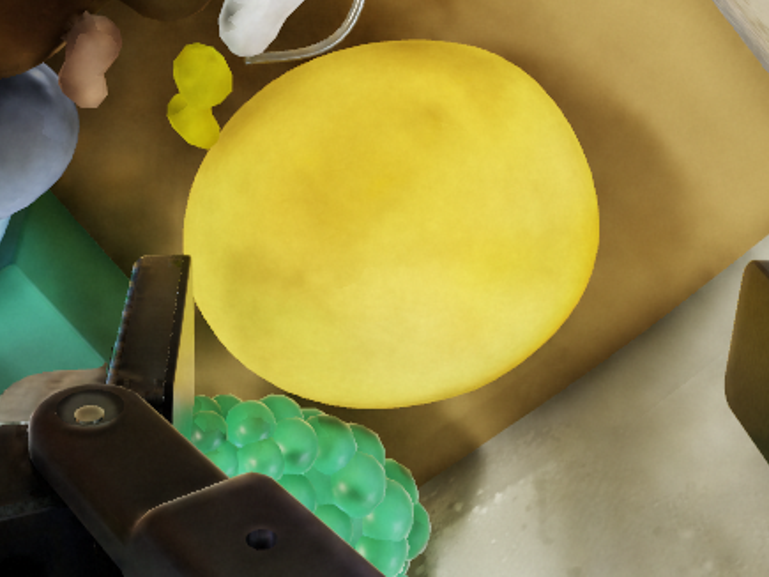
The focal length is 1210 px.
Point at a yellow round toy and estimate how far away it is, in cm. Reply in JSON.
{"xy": [409, 227], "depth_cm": 16.6}
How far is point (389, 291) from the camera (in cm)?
16.8
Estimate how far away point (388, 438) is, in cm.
25.9
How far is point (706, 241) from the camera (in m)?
0.241
